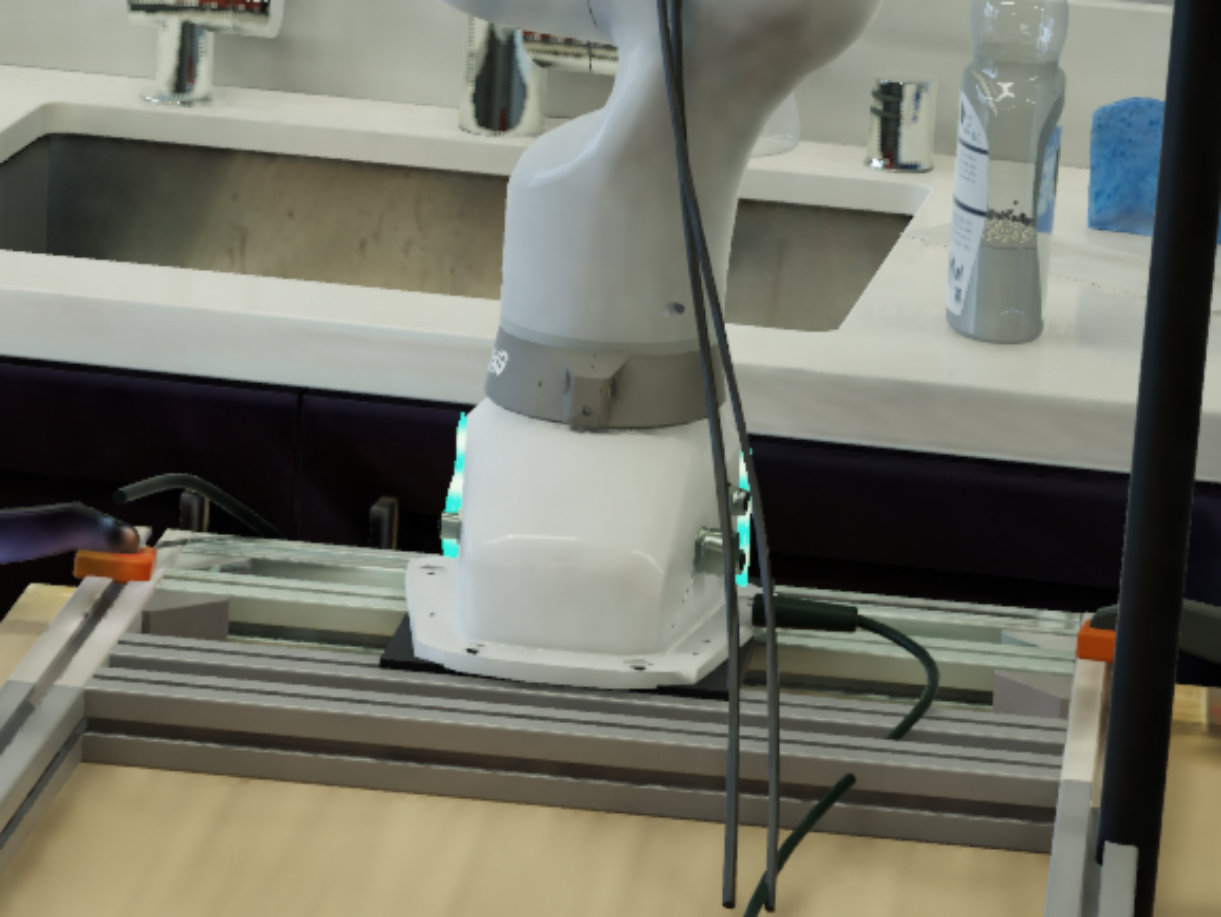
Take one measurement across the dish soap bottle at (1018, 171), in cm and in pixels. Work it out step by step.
True span: about 5.7 cm
Opposite edges: (955, 167), (1058, 174)
Span in the image = sqrt((1058 - 955)^2 + (174 - 167)^2) = 103 px
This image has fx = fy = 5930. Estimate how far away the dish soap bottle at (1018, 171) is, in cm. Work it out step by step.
Distance = focal length * true span / span in the image = 5930 * 5.7 / 103 = 328.2 cm
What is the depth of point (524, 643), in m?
2.824
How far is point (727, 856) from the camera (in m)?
2.618
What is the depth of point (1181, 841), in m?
2.758
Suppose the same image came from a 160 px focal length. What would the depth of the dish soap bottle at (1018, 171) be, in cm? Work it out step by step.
Distance = focal length * true span / span in the image = 160 * 5.7 / 103 = 8.9 cm
